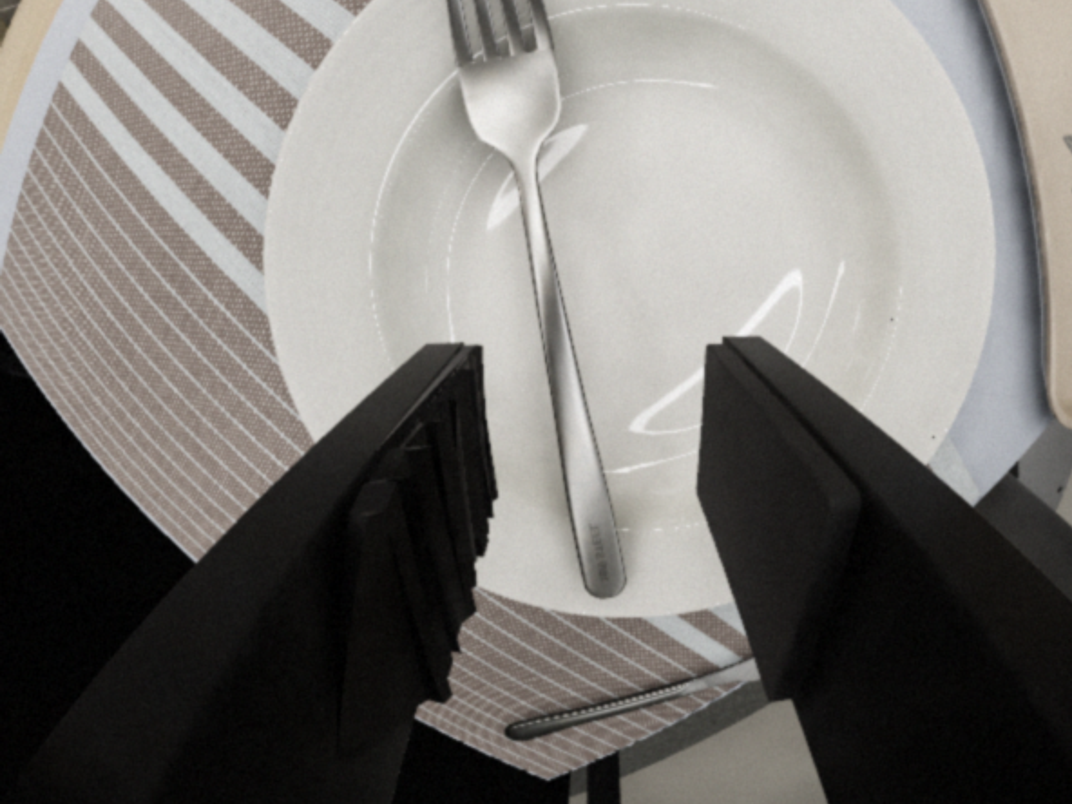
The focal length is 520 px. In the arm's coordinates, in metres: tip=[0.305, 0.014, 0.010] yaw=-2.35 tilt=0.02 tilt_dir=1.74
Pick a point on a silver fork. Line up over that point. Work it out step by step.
Silver fork: at (500, 111)
Where the gripper would land: (592, 322)
Offset right in the picture ≈ -0.021 m
Offset up in the picture ≈ 0.058 m
Picture right, in the arm's axes = (cos(yaw), sin(yaw)) = (cos(-2.35), sin(-2.35)) = (-0.703, -0.711)
Picture up, in the arm's axes = (-sin(yaw), cos(yaw)) = (0.711, -0.703)
Move = offset right × picture right + offset up × picture up = -0.021 × (-0.703, -0.711) + 0.058 × (0.711, -0.703) = (0.056, -0.026) m
Target = tip + move = (0.305, 0.014) + (0.056, -0.026) = (0.361, -0.012) m
Length of the move = √(0.056² + (-0.026)²) = 0.062 m
Lined up already (within 0.02 m)? 0.062 ≥ 0.02, so no
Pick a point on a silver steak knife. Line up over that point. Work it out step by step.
Silver steak knife: at (716, 678)
Where the gripper would land: (592, 322)
Offset right in the picture ≈ 0.057 m
Offset up in the picture ≈ -0.176 m
Picture right, in the arm's axes = (cos(yaw), sin(yaw)) = (cos(-2.35), sin(-2.35)) = (-0.703, -0.711)
Picture up, in the arm's axes = (-sin(yaw), cos(yaw)) = (0.711, -0.703)
Move = offset right × picture right + offset up × picture up = 0.057 × (-0.703, -0.711) + (-0.176) × (0.711, -0.703) = (-0.165, 0.083) m
Target = tip + move = (0.305, 0.014) + (-0.165, 0.083) = (0.140, 0.097) m
Length of the move = √((-0.165)² + 0.083²) = 0.185 m
Lined up already (within 0.02 m)? 0.185 ≥ 0.02, so no
